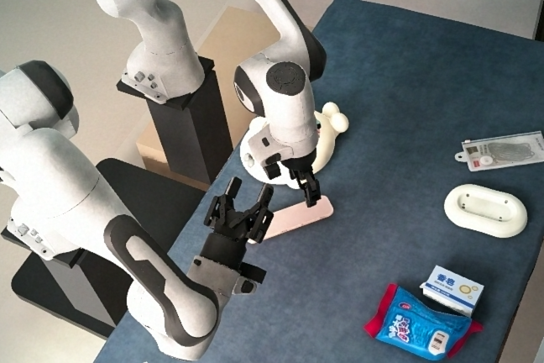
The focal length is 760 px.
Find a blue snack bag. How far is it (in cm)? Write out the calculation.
Position in the image: (422, 331)
Endpoints: (378, 308), (461, 346)
Apparent size = √((461 - 378)² + (346 - 308)²) = 91 px
True size ≈ 17.0 cm
Depth = focal length × true size / apparent size = 760 × 17.0 / 91 = 142.0 cm
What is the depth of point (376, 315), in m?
1.503
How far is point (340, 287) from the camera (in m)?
1.582
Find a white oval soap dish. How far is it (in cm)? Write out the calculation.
Position in the image: (484, 218)
Endpoints: (445, 200), (527, 221)
Apparent size = √((527 - 445)² + (221 - 200)²) = 85 px
True size ≈ 16.9 cm
Depth = focal length × true size / apparent size = 760 × 16.9 / 85 = 151.1 cm
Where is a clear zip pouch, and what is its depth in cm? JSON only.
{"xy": [484, 149], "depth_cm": 171.9}
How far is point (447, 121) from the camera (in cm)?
179.2
